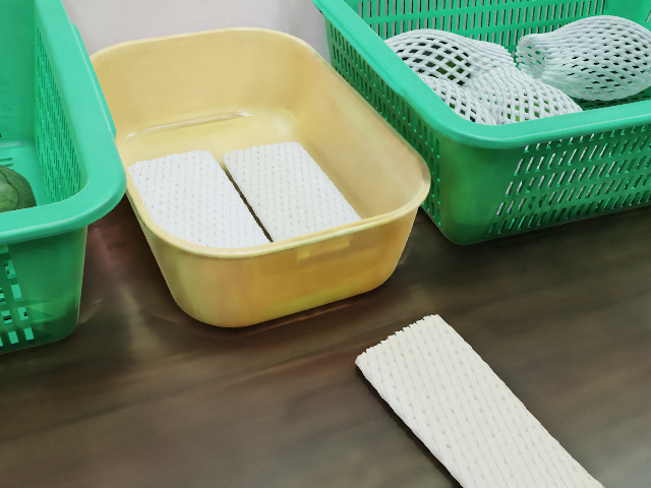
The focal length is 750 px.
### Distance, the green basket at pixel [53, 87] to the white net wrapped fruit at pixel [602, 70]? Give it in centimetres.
41.0

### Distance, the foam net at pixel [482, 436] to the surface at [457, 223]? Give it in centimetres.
14.7

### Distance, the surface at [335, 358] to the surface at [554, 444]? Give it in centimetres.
11.7

